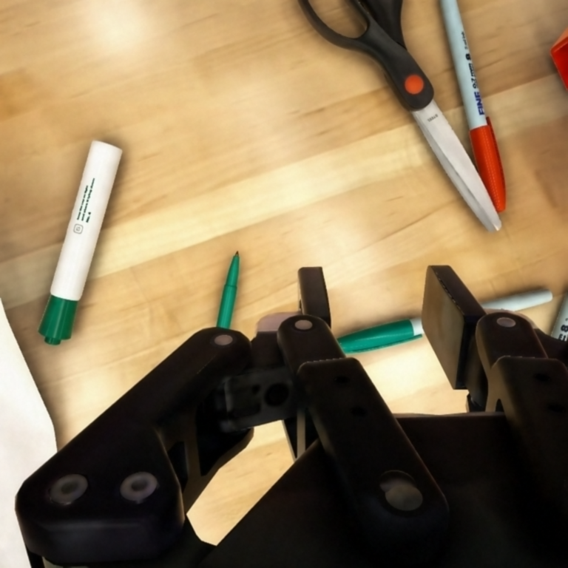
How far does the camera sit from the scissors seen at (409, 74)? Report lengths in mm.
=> 316 mm
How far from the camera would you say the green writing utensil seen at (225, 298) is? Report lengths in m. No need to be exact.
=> 0.32 m
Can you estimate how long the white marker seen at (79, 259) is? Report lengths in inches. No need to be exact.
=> 4 in
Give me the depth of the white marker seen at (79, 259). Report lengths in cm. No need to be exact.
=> 31 cm
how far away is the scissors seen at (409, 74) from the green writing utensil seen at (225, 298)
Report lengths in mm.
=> 169 mm
